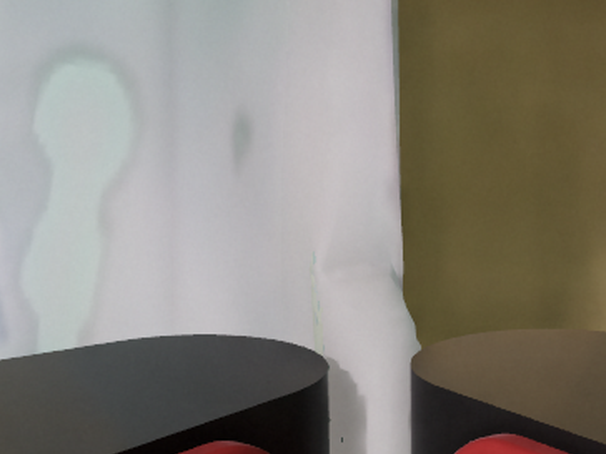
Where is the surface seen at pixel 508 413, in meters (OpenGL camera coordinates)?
(0.016, -0.014, -0.118)

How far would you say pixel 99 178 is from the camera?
0.210 metres

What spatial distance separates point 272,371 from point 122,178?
83 millimetres

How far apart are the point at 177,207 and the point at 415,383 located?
0.082 metres

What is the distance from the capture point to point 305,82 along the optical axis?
0.161 meters

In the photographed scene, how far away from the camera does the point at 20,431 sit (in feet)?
0.380

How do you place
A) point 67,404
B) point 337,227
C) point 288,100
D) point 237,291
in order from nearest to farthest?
point 67,404, point 337,227, point 288,100, point 237,291

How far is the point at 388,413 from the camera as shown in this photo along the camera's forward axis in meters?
0.134

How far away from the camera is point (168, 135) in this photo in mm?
206

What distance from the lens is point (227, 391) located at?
12.5 centimetres

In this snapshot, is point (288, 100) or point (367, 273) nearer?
point (367, 273)

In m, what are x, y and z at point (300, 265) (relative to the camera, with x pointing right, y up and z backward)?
(0.000, -0.004, -0.157)

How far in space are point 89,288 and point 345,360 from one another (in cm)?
8.4

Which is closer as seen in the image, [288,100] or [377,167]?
[377,167]

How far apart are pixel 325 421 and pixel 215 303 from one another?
0.068 metres

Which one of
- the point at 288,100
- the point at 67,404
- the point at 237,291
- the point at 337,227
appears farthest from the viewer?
the point at 237,291

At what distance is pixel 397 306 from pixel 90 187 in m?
0.082

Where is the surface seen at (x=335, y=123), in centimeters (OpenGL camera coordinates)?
(0.3, 1.0, -15.1)

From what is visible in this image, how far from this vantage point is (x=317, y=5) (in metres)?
0.160

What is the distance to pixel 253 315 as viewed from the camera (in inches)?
7.21

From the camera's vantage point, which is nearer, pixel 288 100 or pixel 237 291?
pixel 288 100

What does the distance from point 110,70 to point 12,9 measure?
0.016 meters

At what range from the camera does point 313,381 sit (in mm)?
127
